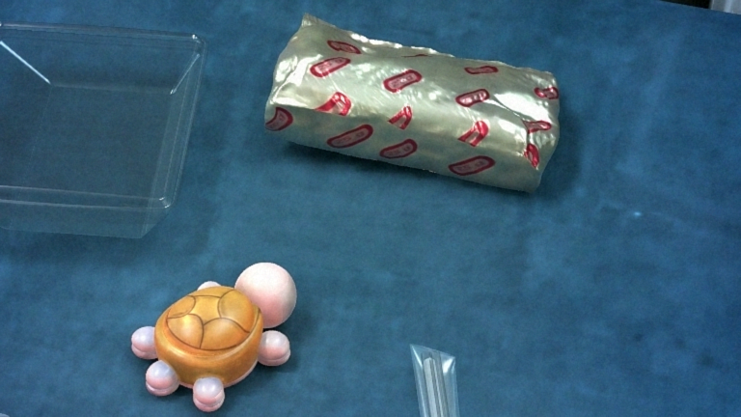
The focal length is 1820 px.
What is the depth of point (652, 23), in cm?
104.9
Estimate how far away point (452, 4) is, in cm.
105.5
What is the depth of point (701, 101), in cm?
99.7
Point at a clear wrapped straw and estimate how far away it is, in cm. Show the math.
Position in the image: (441, 392)
Edges: (416, 381), (456, 378)
Size in pixels = √((456 − 416)² + (381 − 378)²) = 40 px
Real size ≈ 1.8 cm
Distance = focal length × real size / size in pixels = 1820 × 1.8 / 40 = 81.9 cm
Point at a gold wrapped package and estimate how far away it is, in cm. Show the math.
Position in the image: (316, 88)
Edges: (274, 71), (558, 140)
Size in pixels = √((558 − 274)² + (140 − 71)²) = 292 px
Real size ≈ 14.9 cm
Distance = focal length × real size / size in pixels = 1820 × 14.9 / 292 = 92.9 cm
